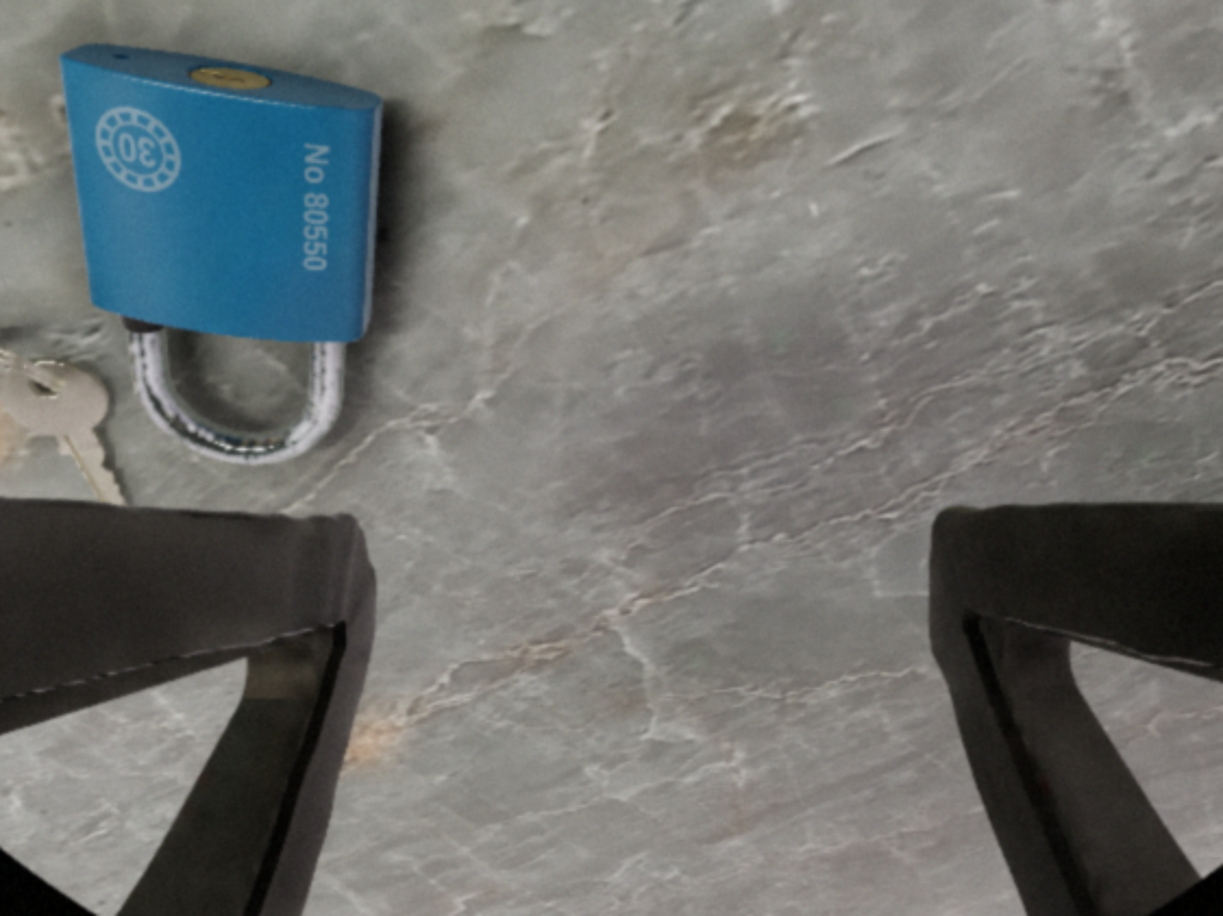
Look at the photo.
Planning a pinch grasp on the large blue padlock at [290, 255]: how wide is it (millimeters)? Reply in plain English. Answer: The width across the large blue padlock at [290, 255] works out to 38 mm.
Tell which is farther away: the small silver key or the large blue padlock at [290, 255]. Reply in plain English. Answer: For the small silver key versus the large blue padlock at [290, 255], the deeper object is the small silver key.
